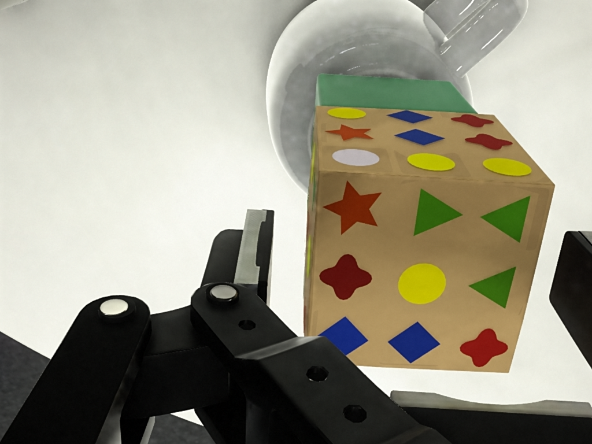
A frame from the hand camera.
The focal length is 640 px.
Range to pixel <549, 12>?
316 mm.
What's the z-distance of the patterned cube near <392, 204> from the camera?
144 mm.
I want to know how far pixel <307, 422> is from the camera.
82 mm.
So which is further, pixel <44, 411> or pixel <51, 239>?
Pixel <51, 239>.
